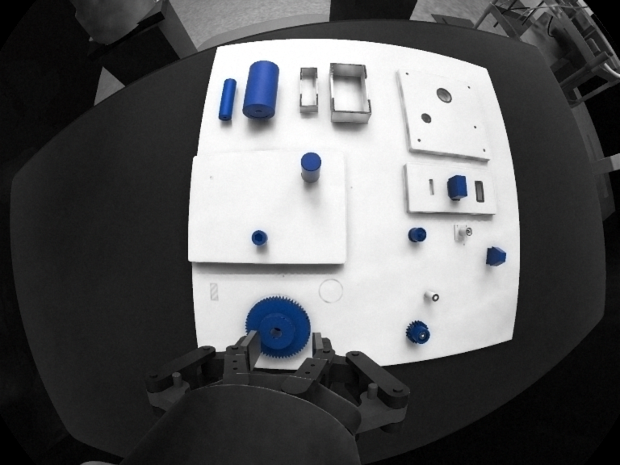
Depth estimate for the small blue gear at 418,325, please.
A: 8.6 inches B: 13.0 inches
A
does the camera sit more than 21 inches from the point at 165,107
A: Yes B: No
B
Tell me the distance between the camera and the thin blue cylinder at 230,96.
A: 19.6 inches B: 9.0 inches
B
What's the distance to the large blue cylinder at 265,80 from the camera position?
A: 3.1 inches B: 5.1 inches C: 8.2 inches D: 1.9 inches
C
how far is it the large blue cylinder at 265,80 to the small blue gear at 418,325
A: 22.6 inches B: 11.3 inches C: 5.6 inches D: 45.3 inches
B
